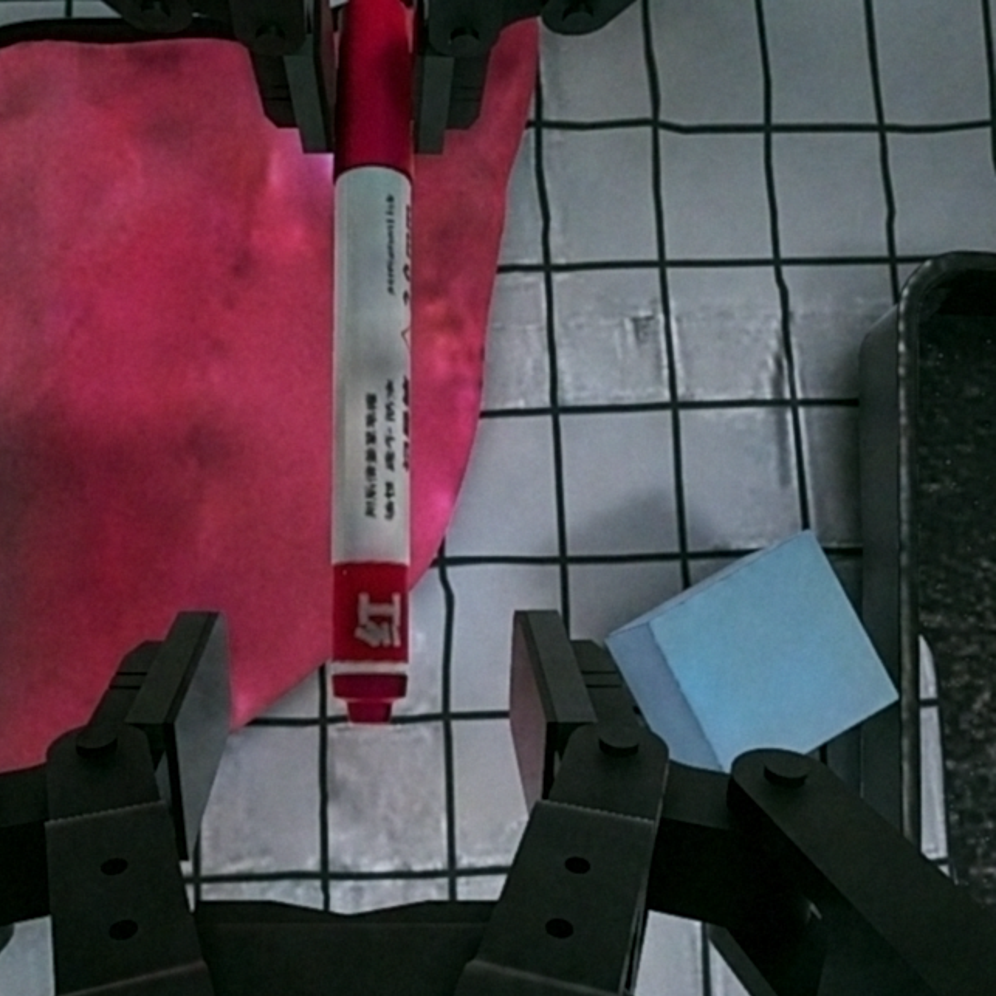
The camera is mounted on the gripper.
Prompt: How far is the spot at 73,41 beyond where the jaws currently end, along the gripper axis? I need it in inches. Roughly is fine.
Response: roughly 9 inches

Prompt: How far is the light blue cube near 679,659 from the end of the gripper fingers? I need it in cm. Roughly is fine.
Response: roughly 14 centimetres

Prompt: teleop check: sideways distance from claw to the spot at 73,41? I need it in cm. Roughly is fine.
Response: 10 centimetres to the left

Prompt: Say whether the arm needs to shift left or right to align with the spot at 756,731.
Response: right

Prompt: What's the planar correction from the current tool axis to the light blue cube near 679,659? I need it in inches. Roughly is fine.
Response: 3 inches to the right, then 2 inches down

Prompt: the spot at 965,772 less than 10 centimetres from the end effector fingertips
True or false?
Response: false

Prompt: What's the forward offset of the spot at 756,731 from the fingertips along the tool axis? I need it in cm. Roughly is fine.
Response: roughly 9 centimetres

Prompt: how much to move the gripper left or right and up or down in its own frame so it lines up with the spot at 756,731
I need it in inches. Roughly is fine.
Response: 4 inches to the right, then 3 inches down

